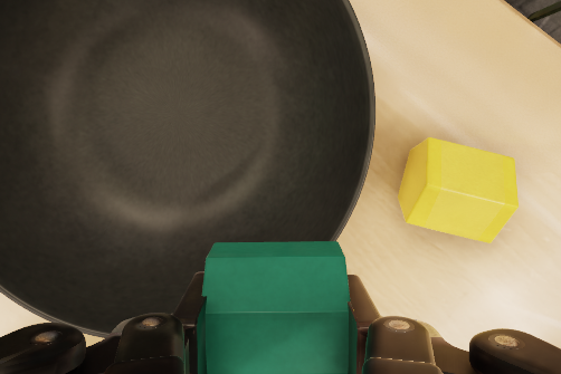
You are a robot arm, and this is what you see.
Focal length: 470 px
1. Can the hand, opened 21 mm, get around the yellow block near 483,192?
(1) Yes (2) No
(2) No
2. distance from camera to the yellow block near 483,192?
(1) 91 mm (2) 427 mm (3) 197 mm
(3) 197 mm
